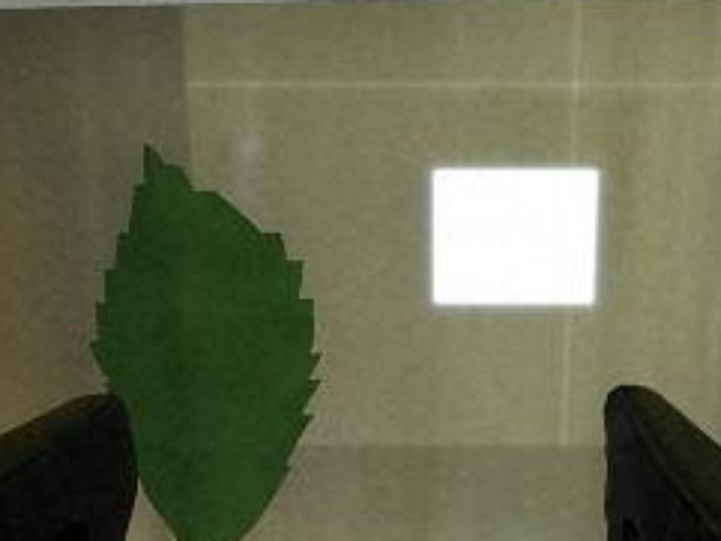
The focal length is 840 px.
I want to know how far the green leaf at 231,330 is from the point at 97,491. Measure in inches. 1.9
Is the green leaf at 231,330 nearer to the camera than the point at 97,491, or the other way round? point at 97,491
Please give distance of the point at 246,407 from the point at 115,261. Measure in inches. 1.3
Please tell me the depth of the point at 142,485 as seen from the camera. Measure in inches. 6.0
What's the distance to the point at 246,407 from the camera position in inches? 5.7
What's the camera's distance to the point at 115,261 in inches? 5.6
